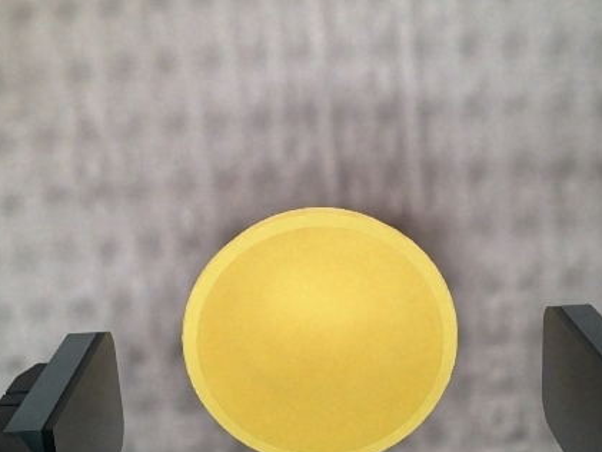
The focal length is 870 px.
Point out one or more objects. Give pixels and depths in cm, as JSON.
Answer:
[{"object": "yellow bowl", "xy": [286, 313], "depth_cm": 17.4}]

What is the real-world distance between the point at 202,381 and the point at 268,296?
0.023m

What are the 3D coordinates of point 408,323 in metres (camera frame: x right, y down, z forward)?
(0.021, 0.019, 0.170)

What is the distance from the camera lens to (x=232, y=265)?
0.163 meters

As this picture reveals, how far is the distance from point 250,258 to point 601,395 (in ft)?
0.230

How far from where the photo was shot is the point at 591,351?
0.127 meters

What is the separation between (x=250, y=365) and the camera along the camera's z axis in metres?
0.173

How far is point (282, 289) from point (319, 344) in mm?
14

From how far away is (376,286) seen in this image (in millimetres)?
172

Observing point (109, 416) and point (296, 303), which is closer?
point (109, 416)

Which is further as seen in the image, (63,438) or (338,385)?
(338,385)

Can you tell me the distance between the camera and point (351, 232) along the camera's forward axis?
0.165 meters

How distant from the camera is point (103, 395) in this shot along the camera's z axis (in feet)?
0.463

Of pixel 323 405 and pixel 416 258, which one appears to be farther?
pixel 323 405

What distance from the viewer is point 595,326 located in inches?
5.34

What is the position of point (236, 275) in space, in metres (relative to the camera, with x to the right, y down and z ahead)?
(-0.012, 0.009, 0.167)

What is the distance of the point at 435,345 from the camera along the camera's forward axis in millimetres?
161
